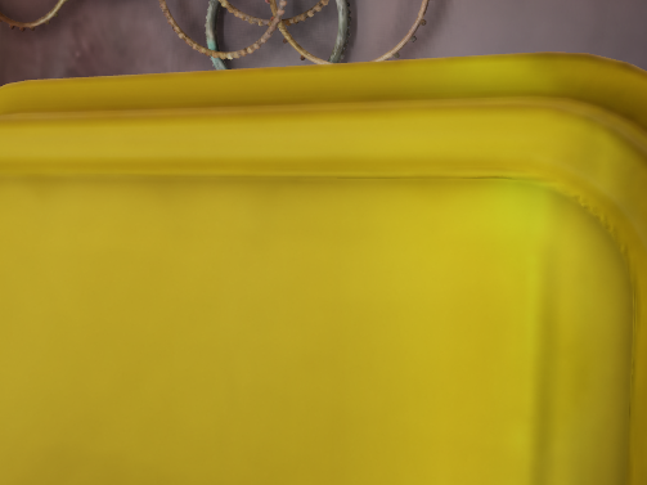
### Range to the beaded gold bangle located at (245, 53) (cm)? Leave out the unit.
29.6

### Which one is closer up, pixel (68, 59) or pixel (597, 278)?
pixel (597, 278)

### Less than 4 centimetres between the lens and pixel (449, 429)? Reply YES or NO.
NO.

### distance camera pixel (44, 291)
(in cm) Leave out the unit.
8.7

